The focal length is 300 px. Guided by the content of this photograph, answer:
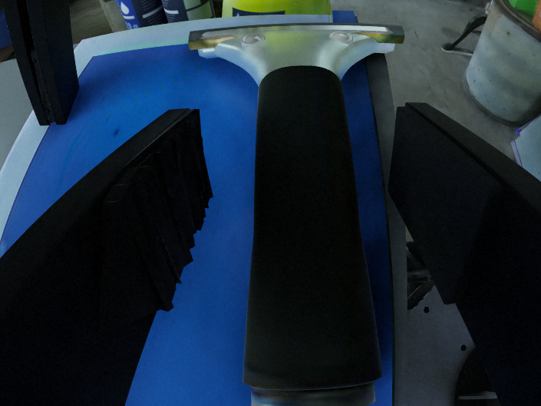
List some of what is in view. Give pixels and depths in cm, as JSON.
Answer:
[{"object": "grey barrel", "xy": [516, 97], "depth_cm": 84.6}]

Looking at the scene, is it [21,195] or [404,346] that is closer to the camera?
[404,346]

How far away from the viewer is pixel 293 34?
11.1 centimetres

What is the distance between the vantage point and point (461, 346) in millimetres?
435

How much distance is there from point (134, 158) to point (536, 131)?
1.267 m

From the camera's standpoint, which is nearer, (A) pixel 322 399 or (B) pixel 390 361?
(A) pixel 322 399

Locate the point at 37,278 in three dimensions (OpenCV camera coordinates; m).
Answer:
(-0.026, 0.009, 0.027)

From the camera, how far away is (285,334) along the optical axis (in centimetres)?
5.7

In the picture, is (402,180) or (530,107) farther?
(530,107)

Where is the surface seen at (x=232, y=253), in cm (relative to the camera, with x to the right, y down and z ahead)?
(-1.2, 1.7, 9.8)

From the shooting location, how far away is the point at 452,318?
46.1cm

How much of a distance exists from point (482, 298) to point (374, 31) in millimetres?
122

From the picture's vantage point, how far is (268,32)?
0.116 metres

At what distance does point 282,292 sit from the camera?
0.059 meters

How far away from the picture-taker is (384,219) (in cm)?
9.7

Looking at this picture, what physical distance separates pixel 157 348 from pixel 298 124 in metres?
0.080

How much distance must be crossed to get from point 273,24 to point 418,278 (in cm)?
70.5

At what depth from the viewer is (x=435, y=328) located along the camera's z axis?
18.05 inches
